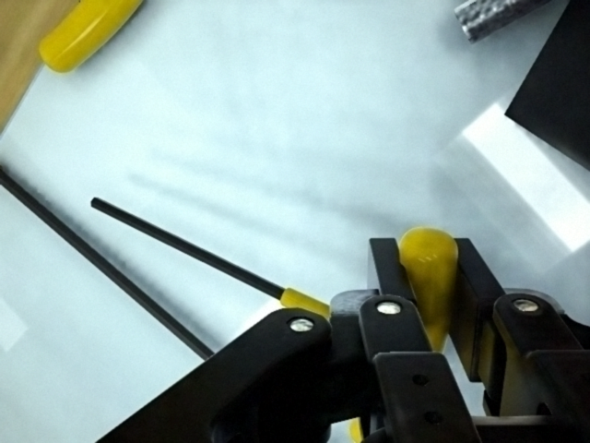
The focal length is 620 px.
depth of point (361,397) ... 13 centimeters
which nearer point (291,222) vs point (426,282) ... Point (426,282)
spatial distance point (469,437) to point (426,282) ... 7 centimeters
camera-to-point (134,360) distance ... 25 centimeters
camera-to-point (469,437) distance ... 8 centimeters
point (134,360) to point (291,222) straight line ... 10 centimeters
